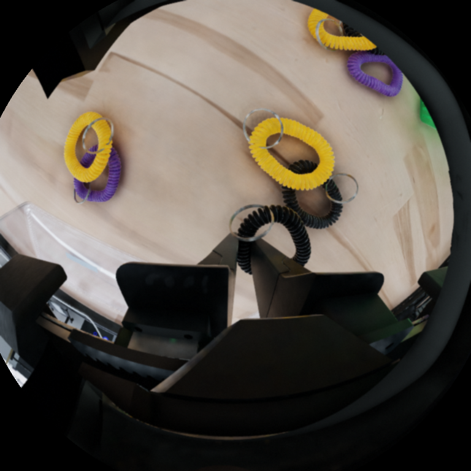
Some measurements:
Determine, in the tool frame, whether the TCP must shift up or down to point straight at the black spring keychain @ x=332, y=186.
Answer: up
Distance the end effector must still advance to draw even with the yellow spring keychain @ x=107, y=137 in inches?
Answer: 0.3
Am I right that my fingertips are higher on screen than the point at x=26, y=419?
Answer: yes
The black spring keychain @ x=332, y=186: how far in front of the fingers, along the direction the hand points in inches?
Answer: 0.7
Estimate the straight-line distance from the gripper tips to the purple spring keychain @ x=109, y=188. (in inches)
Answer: 4.3
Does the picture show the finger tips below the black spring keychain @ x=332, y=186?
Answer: yes
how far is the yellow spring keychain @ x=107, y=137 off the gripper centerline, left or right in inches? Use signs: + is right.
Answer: -3.5
